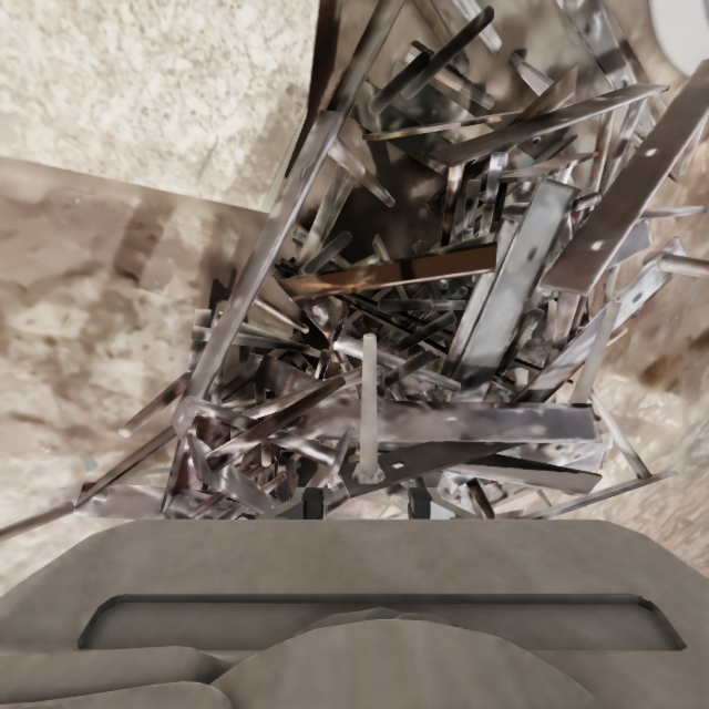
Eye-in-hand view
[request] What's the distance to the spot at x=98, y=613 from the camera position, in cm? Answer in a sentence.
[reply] Looking through the camera, the spot at x=98, y=613 is about 8.0 cm away.
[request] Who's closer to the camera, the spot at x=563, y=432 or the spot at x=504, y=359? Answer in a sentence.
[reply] The spot at x=563, y=432 and the spot at x=504, y=359 differ in depth, and the closer of them is the spot at x=563, y=432.
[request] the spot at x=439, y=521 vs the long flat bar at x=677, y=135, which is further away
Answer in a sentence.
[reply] In terms of distance to the camera, between the spot at x=439, y=521 and the long flat bar at x=677, y=135 the larger belongs to the long flat bar at x=677, y=135.
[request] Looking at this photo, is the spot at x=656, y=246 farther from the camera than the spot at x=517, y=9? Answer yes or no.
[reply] yes
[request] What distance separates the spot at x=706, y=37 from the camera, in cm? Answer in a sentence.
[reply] In this image, the depth of the spot at x=706, y=37 is roughly 39.8 cm.
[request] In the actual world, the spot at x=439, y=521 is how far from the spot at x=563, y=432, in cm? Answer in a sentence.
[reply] The spot at x=439, y=521 and the spot at x=563, y=432 are 31.1 cm apart.
